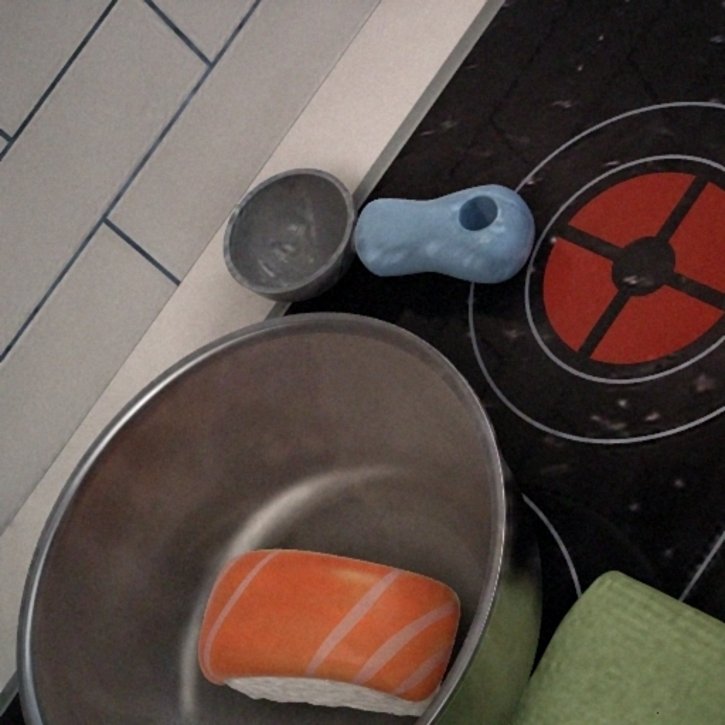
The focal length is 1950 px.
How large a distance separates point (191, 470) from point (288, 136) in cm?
11.9

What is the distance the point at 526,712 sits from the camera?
40.6 centimetres

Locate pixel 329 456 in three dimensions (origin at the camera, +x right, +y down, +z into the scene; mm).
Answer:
(-8, 22, 465)

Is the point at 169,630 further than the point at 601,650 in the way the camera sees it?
Yes

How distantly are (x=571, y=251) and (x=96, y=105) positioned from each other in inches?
4.96

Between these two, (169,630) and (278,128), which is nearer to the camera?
(169,630)

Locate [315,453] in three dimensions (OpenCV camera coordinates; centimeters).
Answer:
(-1.1, 2.2, 46.5)

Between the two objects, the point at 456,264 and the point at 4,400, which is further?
the point at 4,400

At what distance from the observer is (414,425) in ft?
1.47

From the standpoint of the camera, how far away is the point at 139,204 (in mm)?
513

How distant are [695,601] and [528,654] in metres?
0.04

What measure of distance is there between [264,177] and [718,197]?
139 millimetres

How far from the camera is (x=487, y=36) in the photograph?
0.51m

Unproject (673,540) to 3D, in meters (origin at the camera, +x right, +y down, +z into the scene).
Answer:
(0.066, 0.038, 0.415)

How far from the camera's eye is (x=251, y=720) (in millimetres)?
449

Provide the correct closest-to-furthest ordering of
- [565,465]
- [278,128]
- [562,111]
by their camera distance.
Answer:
1. [565,465]
2. [562,111]
3. [278,128]

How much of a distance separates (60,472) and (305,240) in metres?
0.09

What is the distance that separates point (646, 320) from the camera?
444 millimetres

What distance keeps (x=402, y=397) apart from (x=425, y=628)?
0.06 m

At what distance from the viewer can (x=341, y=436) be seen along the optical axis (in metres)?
0.46

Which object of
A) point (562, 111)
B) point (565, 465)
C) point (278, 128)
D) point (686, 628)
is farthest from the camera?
point (278, 128)

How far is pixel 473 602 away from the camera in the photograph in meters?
0.43

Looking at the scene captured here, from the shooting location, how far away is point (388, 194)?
50.3 centimetres
